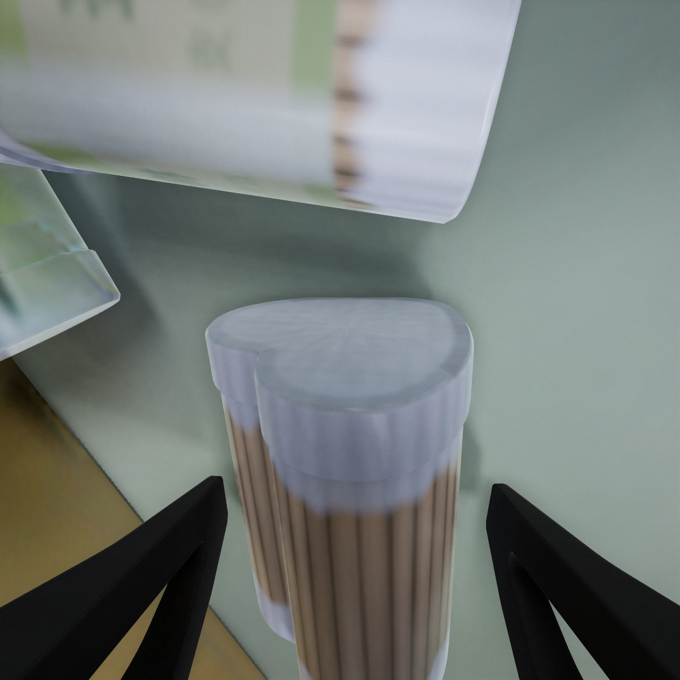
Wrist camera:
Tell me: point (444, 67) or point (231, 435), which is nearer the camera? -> point (444, 67)
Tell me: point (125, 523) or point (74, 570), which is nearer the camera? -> point (74, 570)
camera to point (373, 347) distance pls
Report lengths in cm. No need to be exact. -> 7 cm
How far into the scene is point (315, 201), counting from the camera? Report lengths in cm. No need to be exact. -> 6 cm
